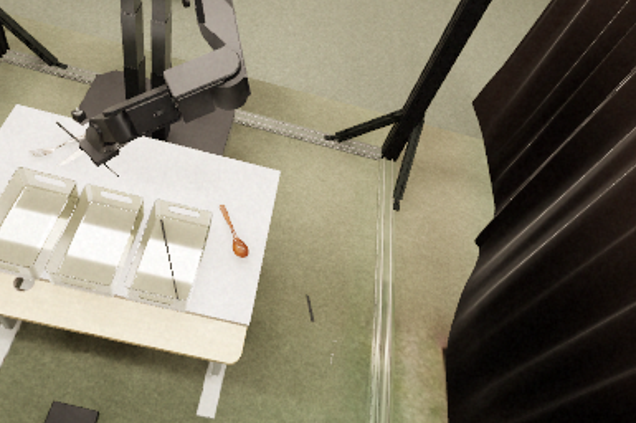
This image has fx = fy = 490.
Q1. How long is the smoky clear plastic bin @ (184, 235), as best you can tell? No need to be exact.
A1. 1 foot

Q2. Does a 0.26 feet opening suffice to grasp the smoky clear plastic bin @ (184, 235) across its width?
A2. no

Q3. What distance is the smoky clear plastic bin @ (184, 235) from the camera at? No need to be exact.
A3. 4 feet

